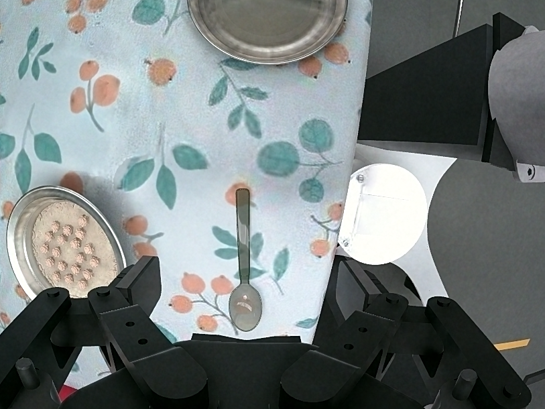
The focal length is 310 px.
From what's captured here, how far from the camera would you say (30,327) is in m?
0.068

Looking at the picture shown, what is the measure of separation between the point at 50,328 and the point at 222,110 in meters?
0.214

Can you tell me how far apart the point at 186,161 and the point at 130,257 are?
0.108 meters

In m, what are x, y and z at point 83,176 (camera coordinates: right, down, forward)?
(-0.175, -0.024, 0.254)

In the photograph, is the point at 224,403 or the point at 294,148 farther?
the point at 294,148

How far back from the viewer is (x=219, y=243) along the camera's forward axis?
27.5cm

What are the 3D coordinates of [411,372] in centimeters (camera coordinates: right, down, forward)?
(23.6, 28.6, 44.8)

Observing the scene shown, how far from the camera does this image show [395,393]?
0.198 ft

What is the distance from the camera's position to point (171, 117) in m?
0.250

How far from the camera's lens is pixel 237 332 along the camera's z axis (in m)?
0.295

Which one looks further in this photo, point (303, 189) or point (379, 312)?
point (303, 189)

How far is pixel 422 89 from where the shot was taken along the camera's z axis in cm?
39.7

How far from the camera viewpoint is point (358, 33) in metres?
0.244

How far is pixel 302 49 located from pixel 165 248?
0.212 meters

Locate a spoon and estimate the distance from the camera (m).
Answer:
(245, 316), 0.287 m

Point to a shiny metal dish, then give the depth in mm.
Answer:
(257, 16), 236 mm

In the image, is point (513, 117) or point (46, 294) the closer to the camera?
point (46, 294)

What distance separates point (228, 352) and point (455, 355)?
64mm

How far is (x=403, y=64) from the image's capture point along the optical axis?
0.463 m
